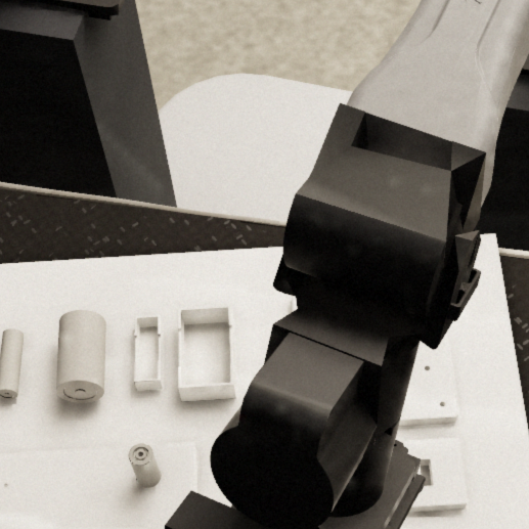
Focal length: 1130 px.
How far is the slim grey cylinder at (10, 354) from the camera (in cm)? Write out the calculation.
Actual size ≈ 5.2 cm
Edge pixels: (6, 398), (13, 328)
Size in the image = √((13 - 6)² + (398 - 328)²) = 70 px
Depth = focal length × actual size / size in the image = 1130 × 5.2 / 70 = 83.9 cm
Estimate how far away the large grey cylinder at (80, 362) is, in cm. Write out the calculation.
Actual size ≈ 6.6 cm
Edge pixels: (80, 402), (82, 310)
Size in the image = √((82 - 80)² + (402 - 310)²) = 92 px
Depth = focal length × actual size / size in the image = 1130 × 6.6 / 92 = 81.1 cm
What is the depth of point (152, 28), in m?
2.061
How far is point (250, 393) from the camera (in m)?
0.450
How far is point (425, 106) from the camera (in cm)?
47.1
